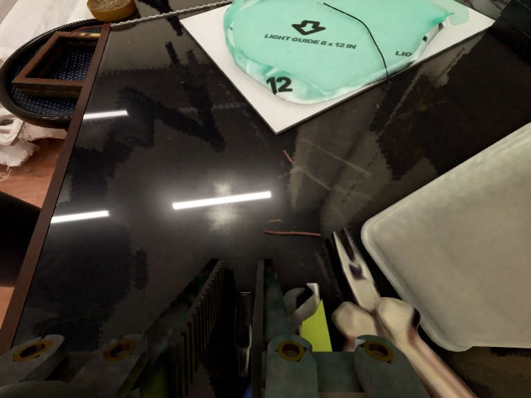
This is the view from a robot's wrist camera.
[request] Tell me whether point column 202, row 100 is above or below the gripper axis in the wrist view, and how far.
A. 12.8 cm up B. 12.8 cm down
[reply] A
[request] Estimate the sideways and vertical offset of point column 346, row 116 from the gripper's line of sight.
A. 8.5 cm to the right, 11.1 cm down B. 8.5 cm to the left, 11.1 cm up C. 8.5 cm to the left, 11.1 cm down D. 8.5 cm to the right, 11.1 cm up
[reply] D
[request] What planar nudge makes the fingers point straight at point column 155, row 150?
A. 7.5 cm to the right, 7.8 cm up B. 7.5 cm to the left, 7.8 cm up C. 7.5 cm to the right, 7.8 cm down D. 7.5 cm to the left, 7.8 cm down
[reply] B
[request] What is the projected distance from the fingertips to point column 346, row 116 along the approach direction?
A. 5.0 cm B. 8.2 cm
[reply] B
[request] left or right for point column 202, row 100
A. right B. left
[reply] B
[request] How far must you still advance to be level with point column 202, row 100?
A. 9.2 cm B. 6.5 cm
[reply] A
